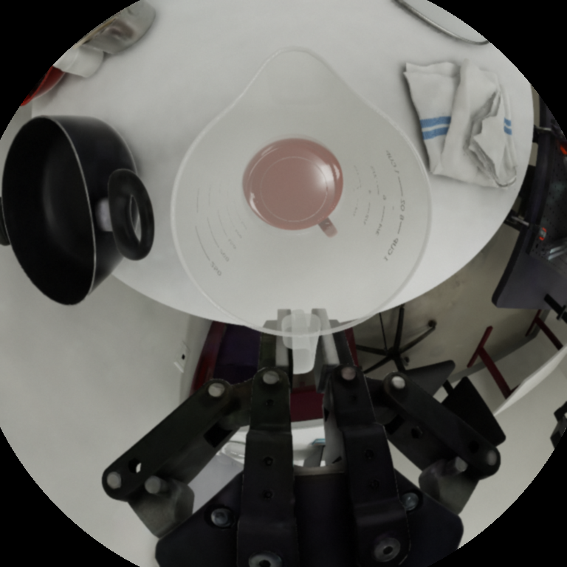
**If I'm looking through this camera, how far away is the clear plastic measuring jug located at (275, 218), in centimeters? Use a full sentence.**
The clear plastic measuring jug located at (275, 218) lies at roughly 14.3 centimetres from the camera.

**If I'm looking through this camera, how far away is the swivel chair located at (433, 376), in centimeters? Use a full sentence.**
The swivel chair located at (433, 376) lies at roughly 93.1 centimetres from the camera.

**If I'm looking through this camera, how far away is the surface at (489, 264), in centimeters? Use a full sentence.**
The surface at (489, 264) lies at roughly 110.6 centimetres from the camera.

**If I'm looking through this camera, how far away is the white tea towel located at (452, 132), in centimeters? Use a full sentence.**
The white tea towel located at (452, 132) lies at roughly 16.4 centimetres from the camera.

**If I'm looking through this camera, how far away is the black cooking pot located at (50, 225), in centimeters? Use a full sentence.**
The black cooking pot located at (50, 225) lies at roughly 21.2 centimetres from the camera.

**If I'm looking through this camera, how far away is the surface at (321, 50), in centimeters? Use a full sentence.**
The surface at (321, 50) lies at roughly 13.9 centimetres from the camera.

